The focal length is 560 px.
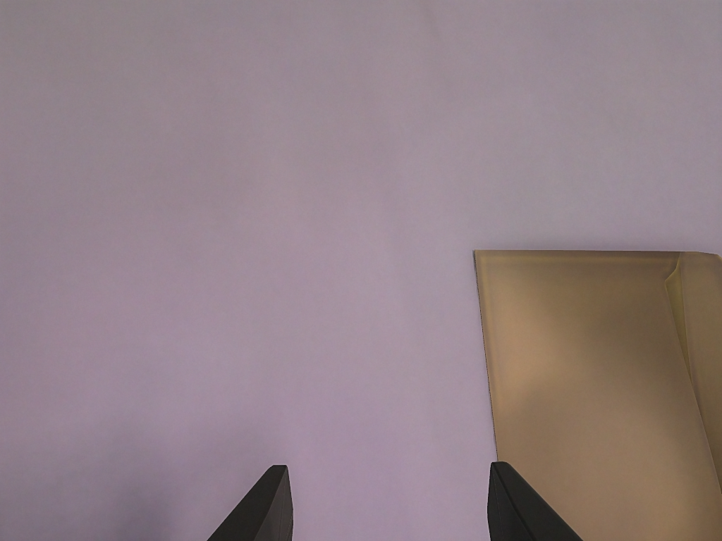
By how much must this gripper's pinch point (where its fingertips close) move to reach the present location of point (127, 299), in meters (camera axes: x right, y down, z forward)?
(-0.086, -0.032, 0.085)

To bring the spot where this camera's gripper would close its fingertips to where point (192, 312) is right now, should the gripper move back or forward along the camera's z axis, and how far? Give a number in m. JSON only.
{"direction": "forward", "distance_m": 0.091}

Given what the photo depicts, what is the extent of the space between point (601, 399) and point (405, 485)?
0.305 feet

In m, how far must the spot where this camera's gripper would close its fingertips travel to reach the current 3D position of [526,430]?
0.138

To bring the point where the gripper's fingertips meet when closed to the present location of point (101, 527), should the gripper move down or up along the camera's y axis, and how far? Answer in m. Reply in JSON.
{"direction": "down", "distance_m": 0.038}

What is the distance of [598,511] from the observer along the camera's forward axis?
22.3 cm

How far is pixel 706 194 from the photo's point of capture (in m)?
0.300

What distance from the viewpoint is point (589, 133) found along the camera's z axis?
0.282m

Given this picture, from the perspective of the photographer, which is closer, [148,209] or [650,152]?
[148,209]

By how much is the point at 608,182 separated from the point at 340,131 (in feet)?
0.461

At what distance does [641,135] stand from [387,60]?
0.475 ft

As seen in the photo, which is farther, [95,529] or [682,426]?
[682,426]

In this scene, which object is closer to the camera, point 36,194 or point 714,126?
point 36,194

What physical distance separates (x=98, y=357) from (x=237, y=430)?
52 millimetres

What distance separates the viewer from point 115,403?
0.182 m

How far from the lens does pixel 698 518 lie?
0.225 metres

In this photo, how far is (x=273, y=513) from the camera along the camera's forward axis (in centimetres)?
8.9

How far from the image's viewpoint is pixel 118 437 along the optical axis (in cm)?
18.0

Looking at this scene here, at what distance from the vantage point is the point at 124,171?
201 mm

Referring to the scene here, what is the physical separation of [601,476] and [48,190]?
0.237m

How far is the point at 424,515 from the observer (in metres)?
0.207

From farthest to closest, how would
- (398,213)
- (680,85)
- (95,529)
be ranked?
(680,85), (398,213), (95,529)

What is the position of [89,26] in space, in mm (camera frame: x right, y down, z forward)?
(-102, -92, 210)

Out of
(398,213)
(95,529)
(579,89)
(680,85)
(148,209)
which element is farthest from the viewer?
(680,85)

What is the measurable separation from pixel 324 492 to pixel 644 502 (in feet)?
0.432

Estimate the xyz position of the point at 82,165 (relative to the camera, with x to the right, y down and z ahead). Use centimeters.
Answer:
(-9.9, -3.7, 19.7)

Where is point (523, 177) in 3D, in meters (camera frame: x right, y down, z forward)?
(0.076, -0.044, 0.261)
